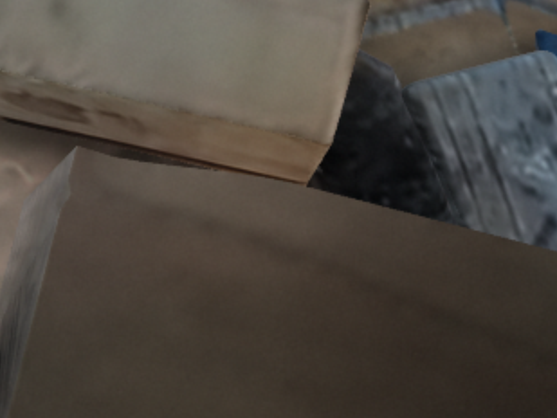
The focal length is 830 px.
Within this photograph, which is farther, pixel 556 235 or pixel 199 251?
pixel 556 235

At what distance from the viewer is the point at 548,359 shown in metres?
0.075

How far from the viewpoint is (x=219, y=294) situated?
0.230ft

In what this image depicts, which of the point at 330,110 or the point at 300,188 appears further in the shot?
the point at 330,110

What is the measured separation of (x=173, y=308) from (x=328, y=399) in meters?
0.015

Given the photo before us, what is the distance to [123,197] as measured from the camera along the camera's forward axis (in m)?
0.070

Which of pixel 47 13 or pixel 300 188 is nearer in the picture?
pixel 300 188

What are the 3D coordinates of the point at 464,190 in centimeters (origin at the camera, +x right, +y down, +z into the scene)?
(4.2, -0.4, 19.1)

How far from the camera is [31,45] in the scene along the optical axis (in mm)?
132

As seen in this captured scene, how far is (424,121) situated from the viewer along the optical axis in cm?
19.3

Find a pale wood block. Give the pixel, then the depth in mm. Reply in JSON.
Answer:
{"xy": [186, 62], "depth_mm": 136}

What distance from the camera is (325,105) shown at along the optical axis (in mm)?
138

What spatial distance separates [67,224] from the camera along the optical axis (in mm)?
69

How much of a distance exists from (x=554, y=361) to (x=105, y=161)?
0.043 metres

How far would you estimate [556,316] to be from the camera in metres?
0.077

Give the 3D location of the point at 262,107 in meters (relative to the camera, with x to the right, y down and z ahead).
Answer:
(-0.003, -0.017, 0.136)

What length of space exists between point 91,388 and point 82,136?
99mm
